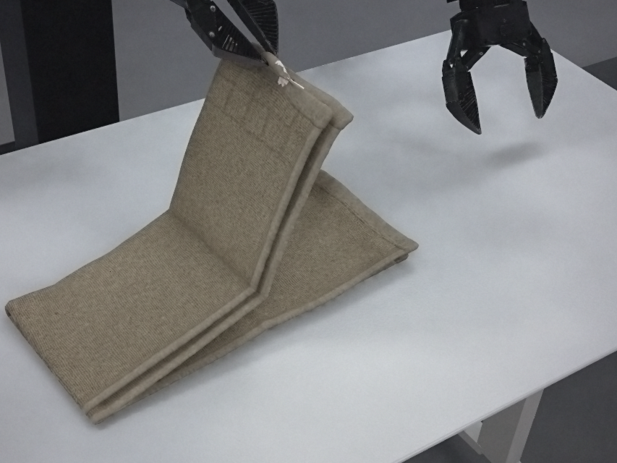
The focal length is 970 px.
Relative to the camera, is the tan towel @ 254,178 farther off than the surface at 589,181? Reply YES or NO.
NO.
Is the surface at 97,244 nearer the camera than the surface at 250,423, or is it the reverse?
surface at 250,423
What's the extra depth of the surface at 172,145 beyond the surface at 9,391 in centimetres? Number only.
31.5
